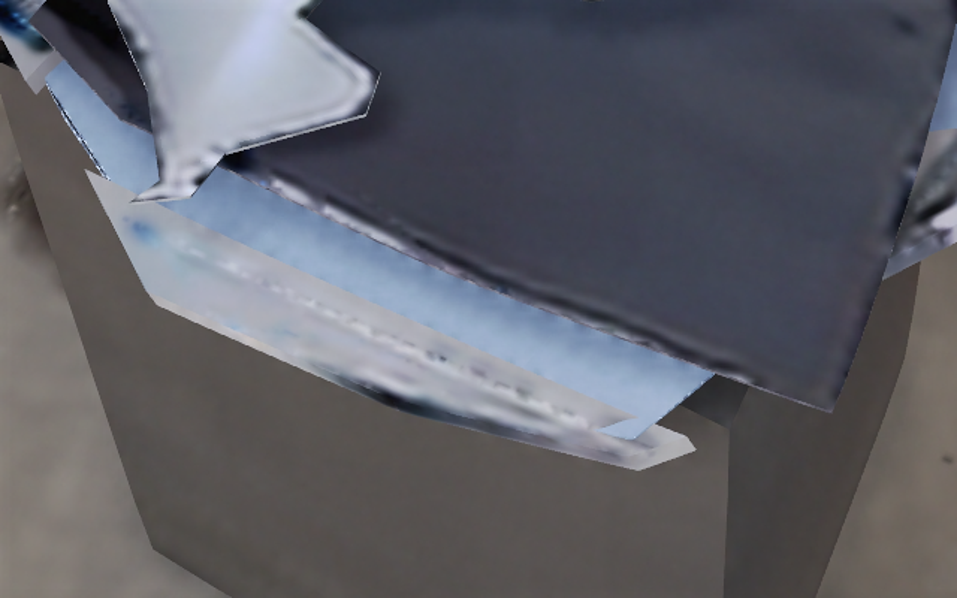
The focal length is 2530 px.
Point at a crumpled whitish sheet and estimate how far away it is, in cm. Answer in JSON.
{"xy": [198, 93], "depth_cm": 47.6}
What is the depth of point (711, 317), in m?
0.459
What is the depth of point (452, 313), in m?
0.475
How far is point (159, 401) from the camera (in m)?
0.616
